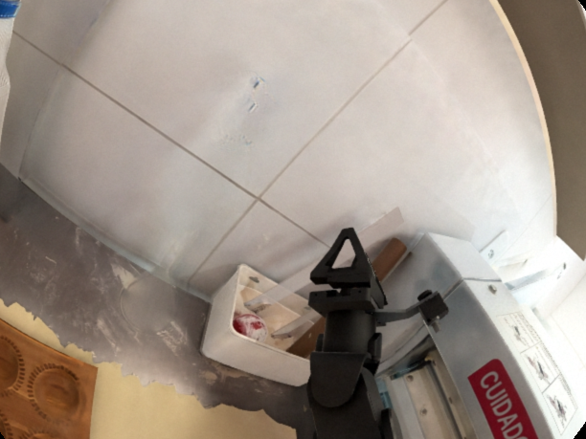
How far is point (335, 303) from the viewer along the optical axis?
0.751 ft

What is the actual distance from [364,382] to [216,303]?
235mm

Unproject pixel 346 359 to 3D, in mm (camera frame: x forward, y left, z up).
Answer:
(198, -49, -127)

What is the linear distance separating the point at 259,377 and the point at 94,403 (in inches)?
9.19

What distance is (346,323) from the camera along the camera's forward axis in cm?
22.9

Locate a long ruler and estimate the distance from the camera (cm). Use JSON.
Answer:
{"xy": [278, 292], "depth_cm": 33.9}

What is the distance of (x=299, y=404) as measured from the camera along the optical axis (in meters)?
0.318

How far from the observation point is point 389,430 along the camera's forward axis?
5.74 inches

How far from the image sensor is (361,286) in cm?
22.8

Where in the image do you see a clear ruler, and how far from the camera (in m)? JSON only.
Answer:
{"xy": [309, 315], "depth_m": 0.353}

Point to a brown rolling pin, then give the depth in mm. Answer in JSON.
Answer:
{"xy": [394, 251], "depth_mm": 343}

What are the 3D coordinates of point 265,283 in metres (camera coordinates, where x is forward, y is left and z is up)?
(0.372, 0.042, -0.098)

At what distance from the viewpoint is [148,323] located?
260 millimetres

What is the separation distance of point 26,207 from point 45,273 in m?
0.111

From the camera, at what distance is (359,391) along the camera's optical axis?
17.9 centimetres

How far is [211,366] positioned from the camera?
279 millimetres

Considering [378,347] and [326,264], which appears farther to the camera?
[326,264]

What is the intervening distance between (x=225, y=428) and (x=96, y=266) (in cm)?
26.3

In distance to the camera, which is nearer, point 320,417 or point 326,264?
point 320,417

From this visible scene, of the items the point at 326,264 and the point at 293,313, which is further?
the point at 293,313
